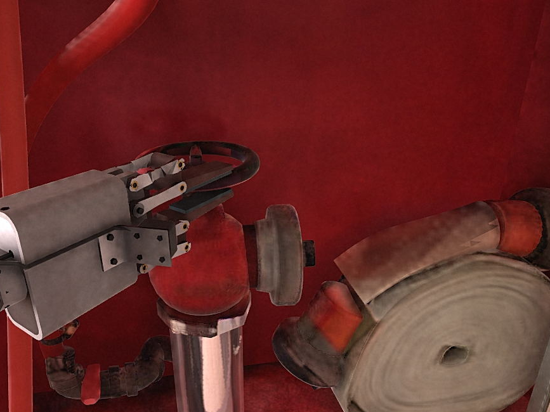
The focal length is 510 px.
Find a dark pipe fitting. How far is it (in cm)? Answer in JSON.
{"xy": [136, 378], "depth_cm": 57.5}
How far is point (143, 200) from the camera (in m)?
0.357
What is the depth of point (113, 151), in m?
0.580
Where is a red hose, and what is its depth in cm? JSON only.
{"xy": [19, 172], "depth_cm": 40.5}
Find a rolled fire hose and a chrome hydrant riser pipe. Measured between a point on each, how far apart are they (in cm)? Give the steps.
Rolled fire hose: pixel (414, 359), depth ≈ 58.5 cm
Chrome hydrant riser pipe: pixel (216, 405), depth ≈ 57.5 cm
Difference across the image ≈ 23.3 cm
Depth difference = 58.5 - 57.5 = 1.0 cm
Straight-line distance = √(difference across the image² + depth difference²) = √(23.3² + 1.0²) = 23.3 cm
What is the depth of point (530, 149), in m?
0.628
